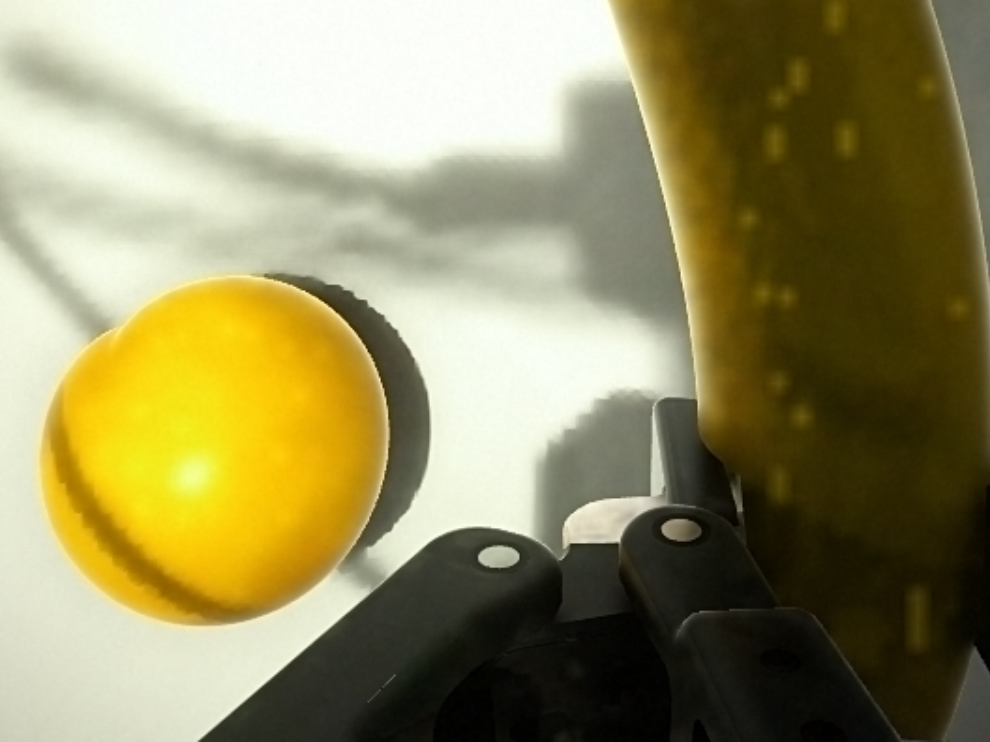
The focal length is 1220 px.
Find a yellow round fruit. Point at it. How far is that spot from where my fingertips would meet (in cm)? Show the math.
Where the fingertips would meet: pixel (811, 460), depth ≈ 17.0 cm
Yellow round fruit: pixel (231, 495), depth ≈ 19.0 cm
Ahead = object depth - fingertip depth = 19.0 - 17.0 = 2.0 cm
Right of the fingertips ≈ -8.5 cm
Down from the fingertips ≈ 0.8 cm
Total distance = sqrt(ahead^2 + right^2 + down^2) = sqrt(2.0^2 + (-8.5)^2 + 0.8^2) = 8.8 cm
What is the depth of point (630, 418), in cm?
24.3
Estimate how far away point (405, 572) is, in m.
0.115
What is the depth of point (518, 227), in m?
0.233
